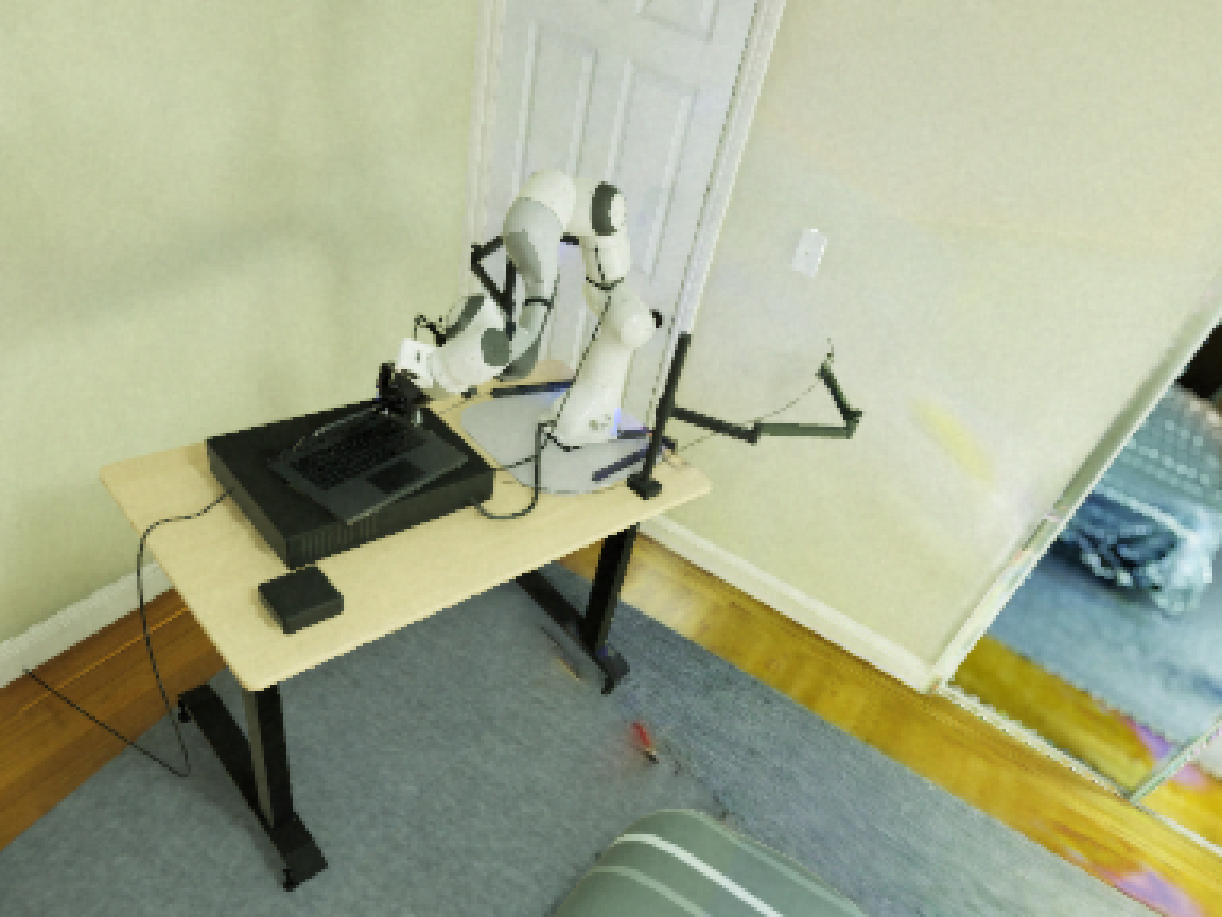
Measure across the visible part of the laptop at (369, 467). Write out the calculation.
Physical size ≈ 18.8 cm
Endpoints: (343, 419), (388, 502)
Apparent size = √((388 - 343)² + (502 - 419)²) = 94 px
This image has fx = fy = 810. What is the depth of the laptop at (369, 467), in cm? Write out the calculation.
Depth = focal length · physical size / apparent size = 810 · 18.8 / 94 = 162.0 cm
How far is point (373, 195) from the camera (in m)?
2.530
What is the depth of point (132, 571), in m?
2.429
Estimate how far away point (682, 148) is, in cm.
246.0
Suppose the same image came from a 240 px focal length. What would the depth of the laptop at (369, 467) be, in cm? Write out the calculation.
Depth = focal length · physical size / apparent size = 240 · 18.8 / 94 = 48.0 cm
